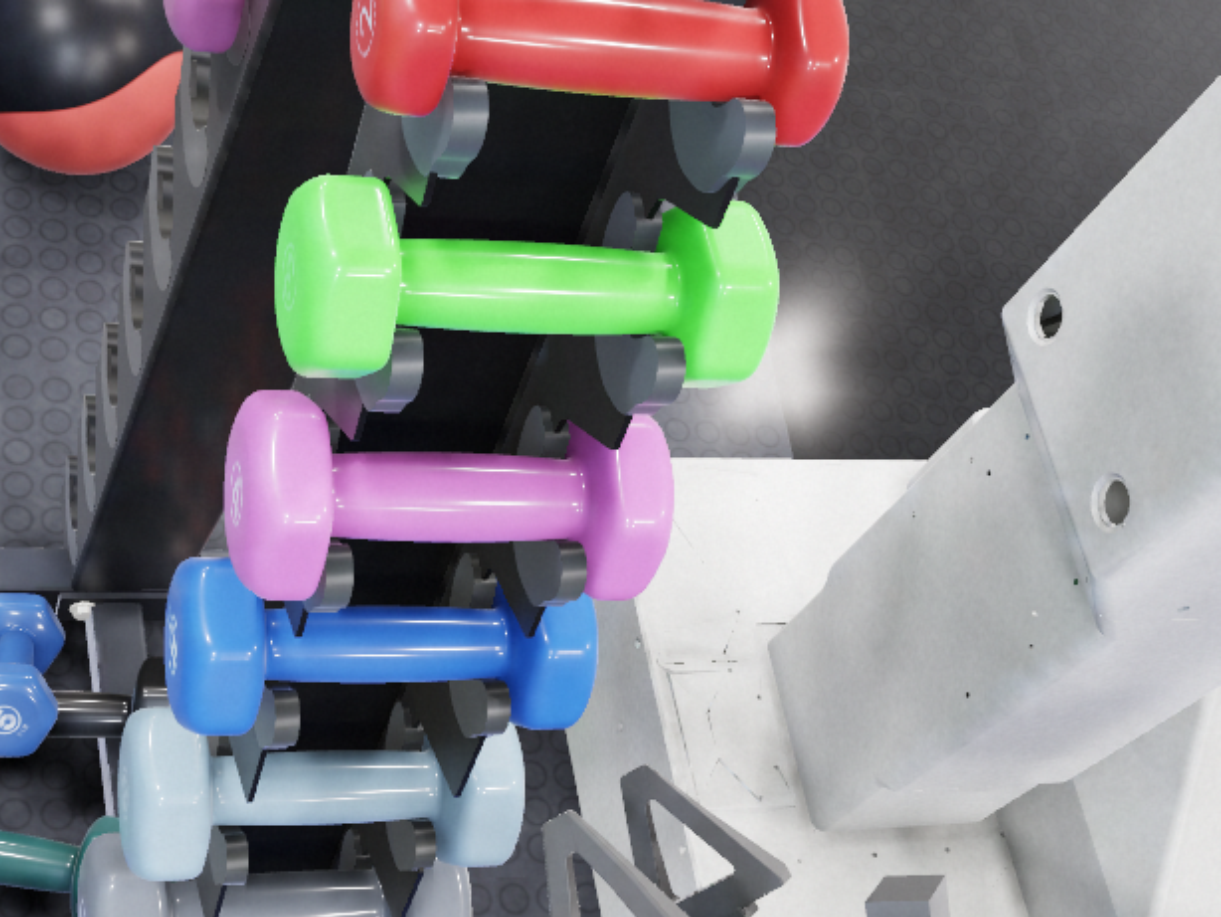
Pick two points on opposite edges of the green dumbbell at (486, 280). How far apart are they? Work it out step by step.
Real span: about 16.1 cm
Edges: (274, 275), (779, 288)
Span in the image = sqrt((779 - 274)^2 + (288 - 275)^2) = 505 px
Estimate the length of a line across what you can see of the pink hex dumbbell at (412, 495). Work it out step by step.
Real span: about 16.2 cm
Edges: (225, 495), (674, 495)
Span in the image = 674 - 225 = 449 px
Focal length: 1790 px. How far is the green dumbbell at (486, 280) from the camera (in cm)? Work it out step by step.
Distance = focal length * real span / span in the image = 1790 * 16.1 / 505 = 57.1 cm
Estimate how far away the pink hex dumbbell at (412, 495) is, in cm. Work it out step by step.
Distance = focal length * real span / span in the image = 1790 * 16.2 / 449 = 64.6 cm
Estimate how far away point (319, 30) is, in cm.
73.1
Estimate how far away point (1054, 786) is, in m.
1.366
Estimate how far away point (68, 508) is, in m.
1.502
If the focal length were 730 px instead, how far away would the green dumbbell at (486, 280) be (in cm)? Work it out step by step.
Distance = focal length * real span / span in the image = 730 * 16.1 / 505 = 23.3 cm
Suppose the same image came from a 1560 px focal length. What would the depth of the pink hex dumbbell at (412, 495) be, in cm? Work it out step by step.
Distance = focal length * real span / span in the image = 1560 * 16.2 / 449 = 56.3 cm
